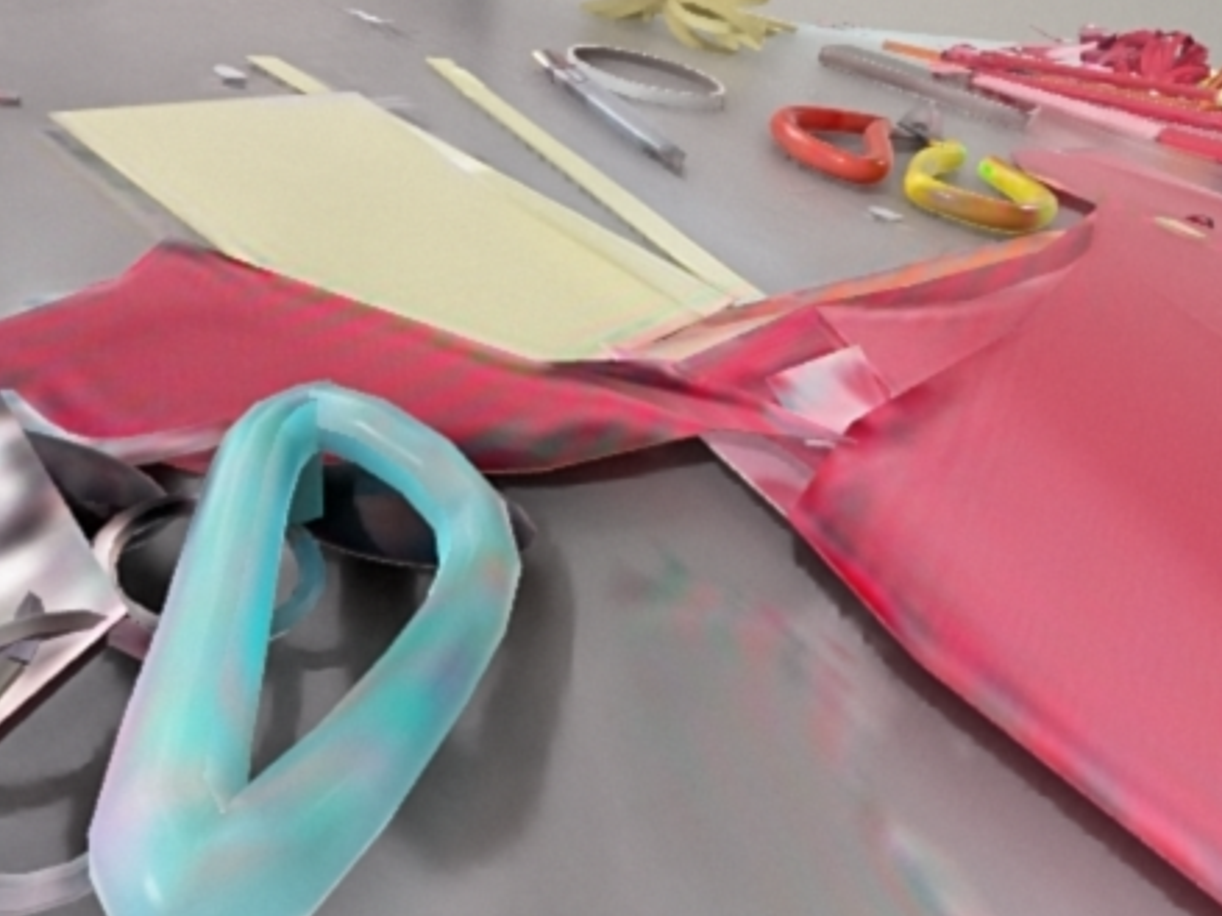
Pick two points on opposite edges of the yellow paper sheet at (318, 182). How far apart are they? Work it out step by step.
Real span ≈ 16.6 cm
Edges: (102, 108), (703, 316)
Span in the image = √((703 − 102)² + (316 − 108)²) = 636 px
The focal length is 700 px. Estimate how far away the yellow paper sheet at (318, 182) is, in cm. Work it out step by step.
Depth = focal length × real span / span in the image = 700 × 16.6 / 636 = 18.3 cm
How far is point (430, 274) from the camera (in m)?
0.151
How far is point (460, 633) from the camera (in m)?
0.060
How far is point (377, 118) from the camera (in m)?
0.224
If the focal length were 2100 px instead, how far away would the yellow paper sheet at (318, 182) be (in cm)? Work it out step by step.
Depth = focal length × real span / span in the image = 2100 × 16.6 / 636 = 54.8 cm
